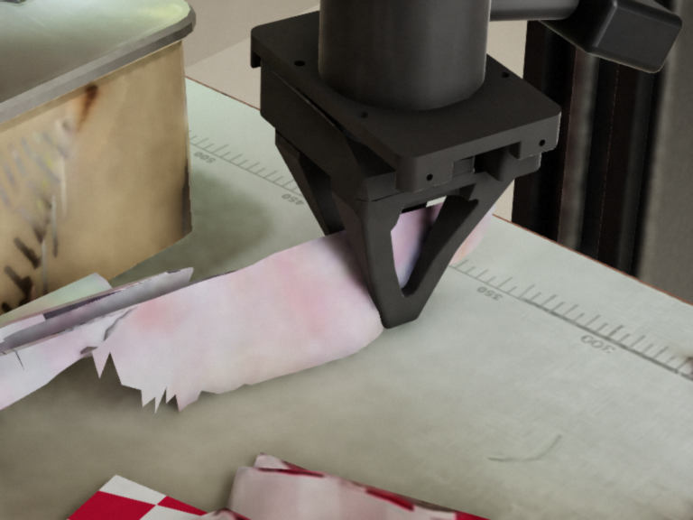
camera to the spot at (669,218) distance pls
Roughly is fine.
Answer: approximately 1.15 m
The spot at (105,147) further away than the spot at (584,236)?
Answer: no
the spot at (599,147) or the spot at (287,278) nearer to camera
Answer: the spot at (287,278)
camera to the spot at (433,21) distance pls
Roughly is fine.
Answer: approximately 0.61 m
camera to the spot at (8,41) distance pls
Roughly is fine.
Answer: approximately 0.69 m
